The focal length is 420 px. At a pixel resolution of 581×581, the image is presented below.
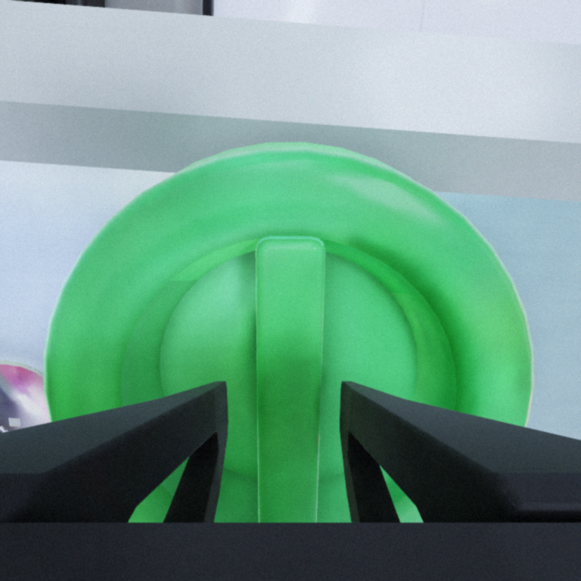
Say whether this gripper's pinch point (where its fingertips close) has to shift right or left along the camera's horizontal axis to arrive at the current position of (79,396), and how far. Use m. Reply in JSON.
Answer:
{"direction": "left", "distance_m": 0.050}

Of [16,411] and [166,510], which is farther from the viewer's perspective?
[16,411]

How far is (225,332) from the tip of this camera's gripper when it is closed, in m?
0.026

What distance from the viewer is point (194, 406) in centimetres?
7.5

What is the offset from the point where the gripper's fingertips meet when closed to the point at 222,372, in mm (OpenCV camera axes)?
(-18, -6, 13)

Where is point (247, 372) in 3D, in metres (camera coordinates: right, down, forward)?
(-0.013, 0.024, 0.123)

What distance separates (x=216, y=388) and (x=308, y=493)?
42 millimetres

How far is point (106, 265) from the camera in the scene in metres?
0.094

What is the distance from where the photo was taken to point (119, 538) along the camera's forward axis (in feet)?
0.092

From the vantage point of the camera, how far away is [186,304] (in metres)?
0.117

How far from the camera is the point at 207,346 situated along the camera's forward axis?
0.396 ft

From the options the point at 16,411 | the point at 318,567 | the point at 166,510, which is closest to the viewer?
the point at 318,567

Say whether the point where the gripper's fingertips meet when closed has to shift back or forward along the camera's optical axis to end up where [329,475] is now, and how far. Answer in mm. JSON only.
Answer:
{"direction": "forward", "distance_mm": 22}

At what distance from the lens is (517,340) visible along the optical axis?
0.324 ft

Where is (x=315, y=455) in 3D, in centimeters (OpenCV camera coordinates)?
(0.6, 4.2, 10.8)

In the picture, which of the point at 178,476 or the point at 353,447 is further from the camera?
the point at 178,476

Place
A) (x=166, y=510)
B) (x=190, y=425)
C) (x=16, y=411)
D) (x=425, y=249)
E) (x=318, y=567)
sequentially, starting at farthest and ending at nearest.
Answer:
(x=16, y=411), (x=166, y=510), (x=425, y=249), (x=190, y=425), (x=318, y=567)

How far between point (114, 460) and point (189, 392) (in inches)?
1.54

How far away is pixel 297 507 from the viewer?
11.1 cm

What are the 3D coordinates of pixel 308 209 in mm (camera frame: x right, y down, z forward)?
(4, -18, 91)

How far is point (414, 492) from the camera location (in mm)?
51

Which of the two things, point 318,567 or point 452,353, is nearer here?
point 318,567

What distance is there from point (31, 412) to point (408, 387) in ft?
1.690

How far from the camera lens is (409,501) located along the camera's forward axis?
0.114 metres

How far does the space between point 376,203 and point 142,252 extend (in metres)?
0.053

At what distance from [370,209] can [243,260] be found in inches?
1.54
